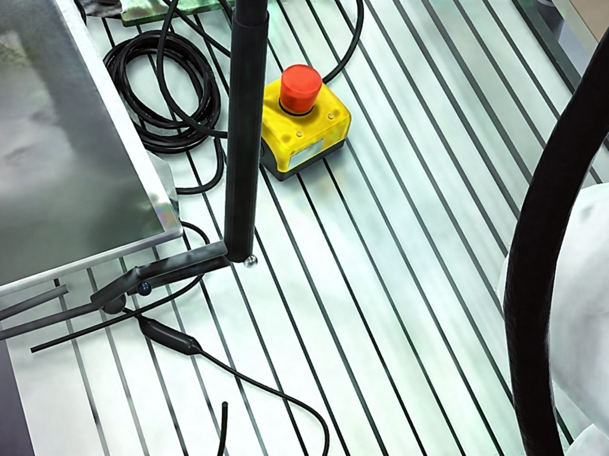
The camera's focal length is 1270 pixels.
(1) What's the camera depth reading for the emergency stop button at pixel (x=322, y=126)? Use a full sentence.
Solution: Relative to the camera, the emergency stop button at pixel (x=322, y=126) sits at a depth of 115.4 centimeters.
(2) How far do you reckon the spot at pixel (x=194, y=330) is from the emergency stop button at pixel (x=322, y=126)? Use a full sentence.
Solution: The distance of the spot at pixel (x=194, y=330) from the emergency stop button at pixel (x=322, y=126) is about 22.3 centimeters.
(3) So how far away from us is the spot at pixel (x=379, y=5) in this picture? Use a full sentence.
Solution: The estimated depth of the spot at pixel (x=379, y=5) from the camera is 133.2 centimeters.
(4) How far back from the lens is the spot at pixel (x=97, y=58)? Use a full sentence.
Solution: Seen from the camera, the spot at pixel (x=97, y=58) lies at a depth of 118.0 centimeters.
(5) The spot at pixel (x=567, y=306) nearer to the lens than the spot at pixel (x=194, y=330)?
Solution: Yes
